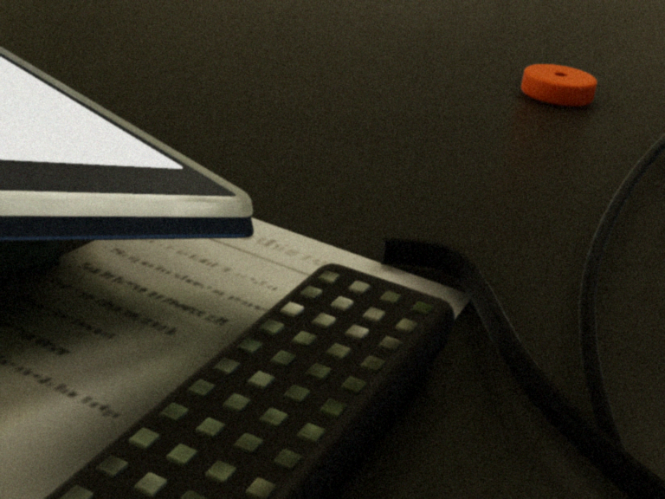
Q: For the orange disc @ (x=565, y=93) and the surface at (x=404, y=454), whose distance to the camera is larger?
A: the orange disc @ (x=565, y=93)
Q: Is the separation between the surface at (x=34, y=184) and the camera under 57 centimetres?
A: yes
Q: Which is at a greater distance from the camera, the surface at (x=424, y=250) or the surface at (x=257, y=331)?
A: the surface at (x=424, y=250)
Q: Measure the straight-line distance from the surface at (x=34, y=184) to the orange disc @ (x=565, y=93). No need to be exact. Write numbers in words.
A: thirty-three centimetres
